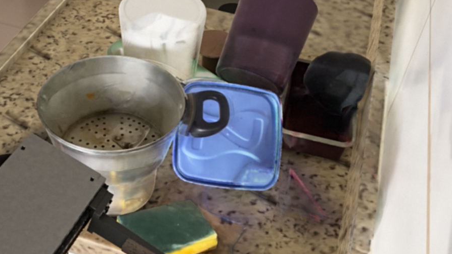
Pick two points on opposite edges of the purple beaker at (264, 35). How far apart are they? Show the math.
Actual size ≈ 11.8 cm
Edges: (231, 24), (302, 48)
Size in pixels = √((302 - 231)² + (48 - 24)²) = 75 px
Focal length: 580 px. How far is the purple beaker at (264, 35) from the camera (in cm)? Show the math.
Distance from the camera = focal length · actual size / size in pixels = 580 · 11.8 / 75 = 91.3 cm
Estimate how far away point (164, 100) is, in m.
0.78
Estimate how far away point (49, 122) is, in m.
0.73
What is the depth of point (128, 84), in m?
0.80
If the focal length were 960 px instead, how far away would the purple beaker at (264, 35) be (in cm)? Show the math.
Distance from the camera = focal length · actual size / size in pixels = 960 · 11.8 / 75 = 151.0 cm
